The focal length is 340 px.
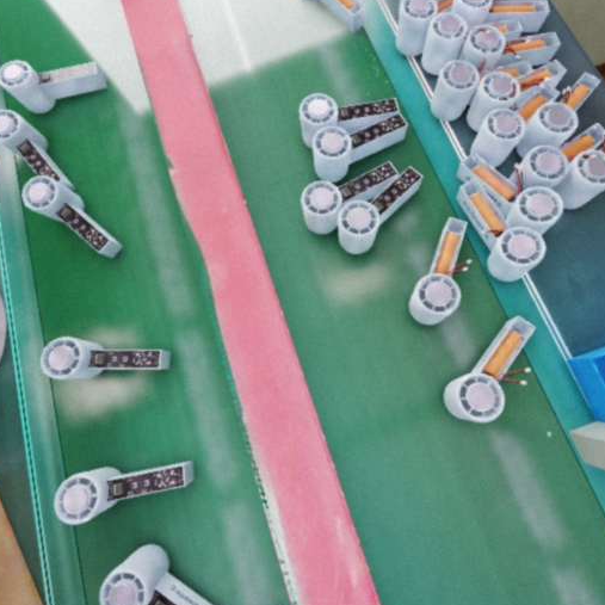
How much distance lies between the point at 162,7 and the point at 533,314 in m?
0.850

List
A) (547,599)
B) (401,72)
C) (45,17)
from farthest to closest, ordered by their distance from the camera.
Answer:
(45,17)
(401,72)
(547,599)

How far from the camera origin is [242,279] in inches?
20.83

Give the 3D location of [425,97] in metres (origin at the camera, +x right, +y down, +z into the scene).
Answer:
(0.205, -0.337, 0.557)

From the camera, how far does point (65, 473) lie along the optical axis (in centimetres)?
51.4

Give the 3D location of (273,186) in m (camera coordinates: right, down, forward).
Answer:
(-0.043, -0.187, 0.566)

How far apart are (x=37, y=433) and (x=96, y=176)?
0.424 meters

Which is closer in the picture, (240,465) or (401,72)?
(240,465)

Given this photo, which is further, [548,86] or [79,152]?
[79,152]

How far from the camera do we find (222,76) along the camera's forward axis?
2.075 feet

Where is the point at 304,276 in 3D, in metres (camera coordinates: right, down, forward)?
(0.006, -0.039, 0.523)

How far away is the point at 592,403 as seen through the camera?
409 millimetres

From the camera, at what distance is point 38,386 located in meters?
0.552

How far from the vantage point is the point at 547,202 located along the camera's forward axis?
0.421 m

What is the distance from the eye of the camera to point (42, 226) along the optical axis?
62.0 cm

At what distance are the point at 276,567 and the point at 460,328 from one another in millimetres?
398

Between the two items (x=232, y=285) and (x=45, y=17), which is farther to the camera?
(x=45, y=17)

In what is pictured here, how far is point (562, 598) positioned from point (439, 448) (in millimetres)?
211

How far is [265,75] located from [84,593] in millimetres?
831

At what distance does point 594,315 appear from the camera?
44.1cm

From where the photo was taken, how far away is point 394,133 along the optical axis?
1.703 feet

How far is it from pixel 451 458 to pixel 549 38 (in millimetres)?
652

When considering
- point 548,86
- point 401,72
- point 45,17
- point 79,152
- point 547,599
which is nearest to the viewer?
point 547,599
